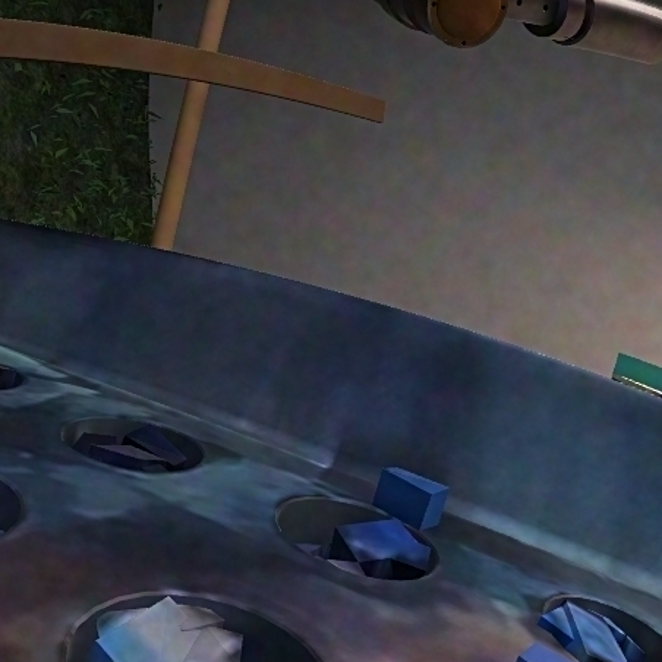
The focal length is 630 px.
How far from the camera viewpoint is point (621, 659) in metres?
0.094

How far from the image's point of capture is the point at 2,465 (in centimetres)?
10.5

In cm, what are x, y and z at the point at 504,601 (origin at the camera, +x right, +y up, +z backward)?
(3.4, -4.8, -10.8)

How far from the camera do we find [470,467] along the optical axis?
14.8cm

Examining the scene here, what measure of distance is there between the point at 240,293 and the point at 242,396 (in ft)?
0.090

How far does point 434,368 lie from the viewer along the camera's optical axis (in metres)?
0.150

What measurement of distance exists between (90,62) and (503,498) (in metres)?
1.031

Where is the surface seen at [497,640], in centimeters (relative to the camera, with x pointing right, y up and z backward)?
(2.9, -4.8, -9.3)

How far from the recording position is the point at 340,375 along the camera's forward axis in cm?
15.8

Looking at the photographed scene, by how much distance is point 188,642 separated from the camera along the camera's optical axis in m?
0.075

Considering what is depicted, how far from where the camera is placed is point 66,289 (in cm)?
18.7

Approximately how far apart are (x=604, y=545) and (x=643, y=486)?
17 mm

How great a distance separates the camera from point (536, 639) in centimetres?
9.6

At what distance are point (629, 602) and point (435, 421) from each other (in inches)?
2.47

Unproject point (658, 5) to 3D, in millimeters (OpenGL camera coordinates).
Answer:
(297, 290, -462)

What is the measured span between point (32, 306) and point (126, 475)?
0.101 meters

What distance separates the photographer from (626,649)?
10.3cm
